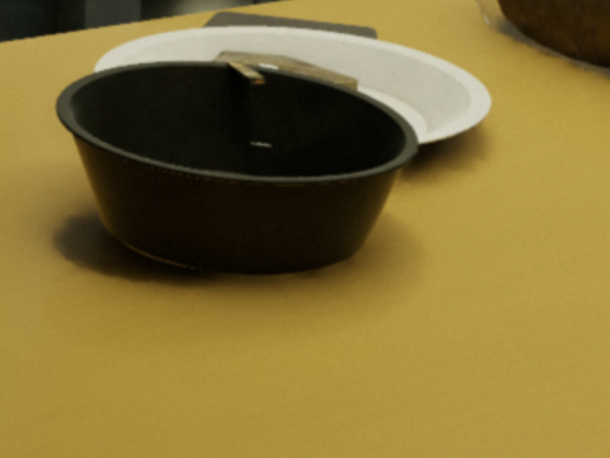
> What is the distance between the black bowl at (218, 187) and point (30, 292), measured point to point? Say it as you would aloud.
one hundred one millimetres
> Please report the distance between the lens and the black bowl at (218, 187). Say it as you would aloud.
one thousand seventy-seven millimetres
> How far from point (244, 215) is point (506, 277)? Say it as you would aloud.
one hundred forty-one millimetres
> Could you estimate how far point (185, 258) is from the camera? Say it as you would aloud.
one thousand one hundred ten millimetres
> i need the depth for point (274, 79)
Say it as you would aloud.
one thousand two hundred twenty-eight millimetres
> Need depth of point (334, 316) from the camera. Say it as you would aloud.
one thousand seventy-seven millimetres
